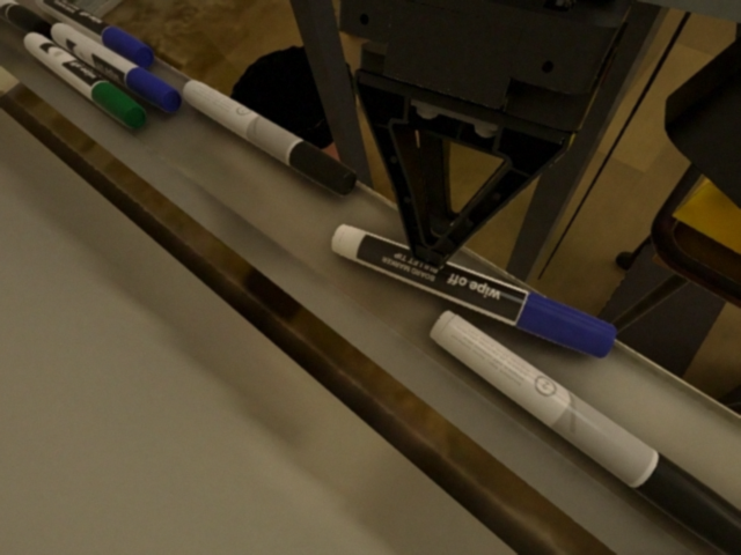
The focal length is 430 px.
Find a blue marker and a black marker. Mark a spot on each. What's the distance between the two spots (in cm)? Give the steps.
Blue marker: pixel (423, 275), depth ≈ 21.0 cm
Black marker: pixel (461, 335), depth ≈ 19.5 cm
Gap in the image plane ≈ 3.1 cm
Depth gap = 21.0 - 19.5 = 1.5 cm
Straight-line distance = √(gap in the image plane² + depth gap²) = √(3.1² + 1.5²) = 3.4 cm
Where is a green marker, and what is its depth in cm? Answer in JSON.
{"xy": [80, 82], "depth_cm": 30.1}
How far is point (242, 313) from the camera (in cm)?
112.2
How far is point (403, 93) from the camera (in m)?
0.129
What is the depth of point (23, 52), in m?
0.352
